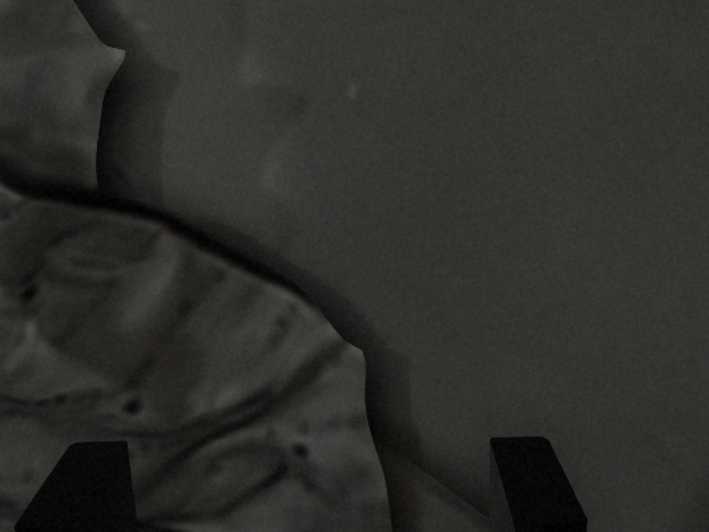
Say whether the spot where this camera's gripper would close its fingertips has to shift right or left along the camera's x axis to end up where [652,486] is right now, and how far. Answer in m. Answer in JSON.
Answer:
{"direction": "right", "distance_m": 0.057}

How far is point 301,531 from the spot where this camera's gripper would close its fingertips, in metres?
0.04

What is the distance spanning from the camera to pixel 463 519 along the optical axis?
15.7 cm

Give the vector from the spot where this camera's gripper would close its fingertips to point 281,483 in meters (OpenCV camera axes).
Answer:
(-0.006, 0.006, 0.036)

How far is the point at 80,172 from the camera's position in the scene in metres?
0.18

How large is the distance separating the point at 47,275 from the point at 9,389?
0.072ft

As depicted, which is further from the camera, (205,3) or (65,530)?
(205,3)

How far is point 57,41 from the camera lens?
197 millimetres

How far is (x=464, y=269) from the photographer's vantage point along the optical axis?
0.601ft

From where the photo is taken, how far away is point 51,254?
172 millimetres

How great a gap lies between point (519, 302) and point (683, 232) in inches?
1.47

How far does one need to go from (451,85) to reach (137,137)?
68 millimetres

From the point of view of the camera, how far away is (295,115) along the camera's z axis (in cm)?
20.1

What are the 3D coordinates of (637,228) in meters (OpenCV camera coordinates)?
(0.057, -0.008, 0.188)

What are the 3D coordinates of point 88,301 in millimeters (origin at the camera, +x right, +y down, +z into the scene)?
(-48, 6, 168)

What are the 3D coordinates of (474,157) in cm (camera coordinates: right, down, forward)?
(2.5, -2.3, 19.6)

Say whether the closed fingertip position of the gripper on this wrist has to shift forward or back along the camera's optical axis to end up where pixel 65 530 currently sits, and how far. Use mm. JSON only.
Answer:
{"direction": "back", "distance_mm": 18}

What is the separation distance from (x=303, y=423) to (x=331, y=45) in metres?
0.09

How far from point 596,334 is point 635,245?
2.2 centimetres

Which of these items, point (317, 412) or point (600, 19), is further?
point (600, 19)

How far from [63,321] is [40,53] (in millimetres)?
63

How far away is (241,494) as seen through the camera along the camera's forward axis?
0.505 ft

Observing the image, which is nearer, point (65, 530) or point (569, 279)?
point (65, 530)

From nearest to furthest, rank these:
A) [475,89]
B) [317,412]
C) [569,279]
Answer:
[317,412] → [569,279] → [475,89]

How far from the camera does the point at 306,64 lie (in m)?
0.21

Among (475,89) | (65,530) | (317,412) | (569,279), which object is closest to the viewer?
(65,530)

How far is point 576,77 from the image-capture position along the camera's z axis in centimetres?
20.5
